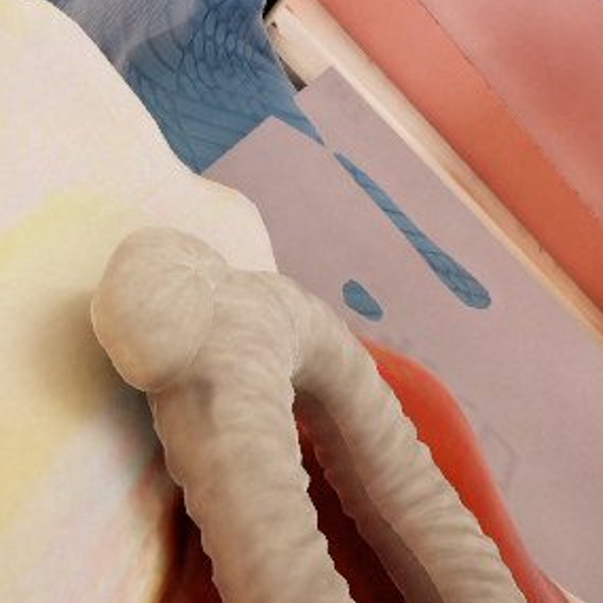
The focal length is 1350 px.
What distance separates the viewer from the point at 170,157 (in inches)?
8.85

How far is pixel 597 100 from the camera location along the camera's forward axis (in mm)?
749

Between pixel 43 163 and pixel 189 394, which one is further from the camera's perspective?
pixel 43 163

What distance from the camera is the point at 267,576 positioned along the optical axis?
15.4cm

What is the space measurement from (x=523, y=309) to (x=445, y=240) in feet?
0.19

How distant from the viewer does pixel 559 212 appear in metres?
0.78

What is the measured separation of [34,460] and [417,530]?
0.195 feet

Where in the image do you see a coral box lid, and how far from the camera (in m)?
(405, 24), 0.768 m

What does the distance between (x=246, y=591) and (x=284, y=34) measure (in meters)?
0.59

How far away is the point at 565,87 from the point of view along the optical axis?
75.3 cm

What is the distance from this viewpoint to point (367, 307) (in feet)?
1.95

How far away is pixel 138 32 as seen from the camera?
538mm

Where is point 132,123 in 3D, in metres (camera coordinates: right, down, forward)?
(-0.027, -0.029, 0.216)

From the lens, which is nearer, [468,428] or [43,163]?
[43,163]

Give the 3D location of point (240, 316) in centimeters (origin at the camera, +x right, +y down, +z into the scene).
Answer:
(-0.8, 0.2, 16.9)

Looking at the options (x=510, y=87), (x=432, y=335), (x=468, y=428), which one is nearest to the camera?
(x=468, y=428)

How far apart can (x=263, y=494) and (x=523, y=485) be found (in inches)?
17.90

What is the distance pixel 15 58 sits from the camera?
0.663 ft
